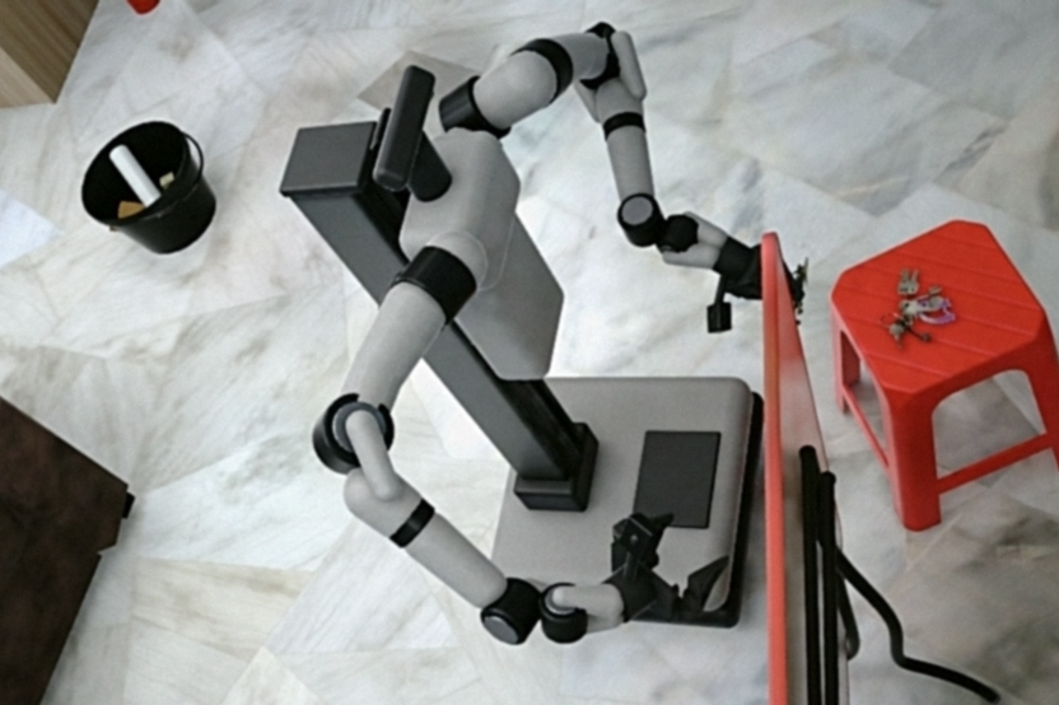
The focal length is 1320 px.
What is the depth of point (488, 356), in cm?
202.2
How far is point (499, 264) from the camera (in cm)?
180.3
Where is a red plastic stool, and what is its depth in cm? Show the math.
Position in the image: (964, 258)
Edges: (894, 247), (990, 473)
Apparent span = √((990 − 894)² + (473 − 247)²) = 246 px
Actual span ≈ 45.1 cm
Distance from the camera = focal length × actual span / apparent span = 1320 × 45.1 / 246 = 242.0 cm
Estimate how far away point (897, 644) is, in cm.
205.5
